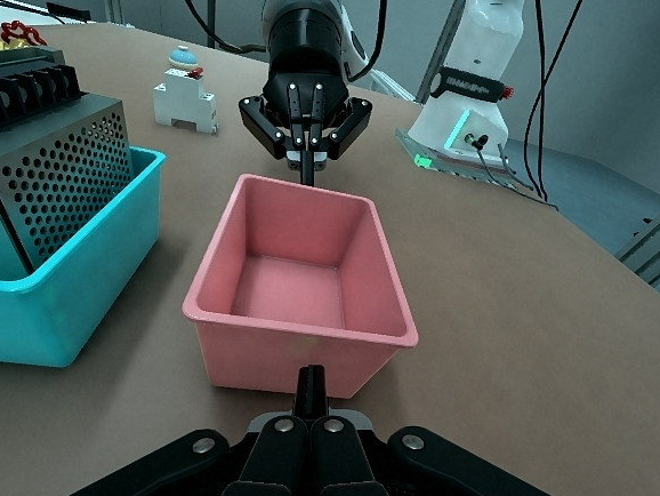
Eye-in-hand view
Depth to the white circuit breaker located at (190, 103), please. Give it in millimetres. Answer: 436 millimeters
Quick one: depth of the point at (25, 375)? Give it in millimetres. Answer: 150 millimeters
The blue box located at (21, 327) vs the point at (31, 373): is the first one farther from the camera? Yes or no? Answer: no
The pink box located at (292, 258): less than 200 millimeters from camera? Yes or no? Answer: no
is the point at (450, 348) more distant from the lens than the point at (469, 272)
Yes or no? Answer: no
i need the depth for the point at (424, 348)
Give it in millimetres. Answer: 237 millimeters
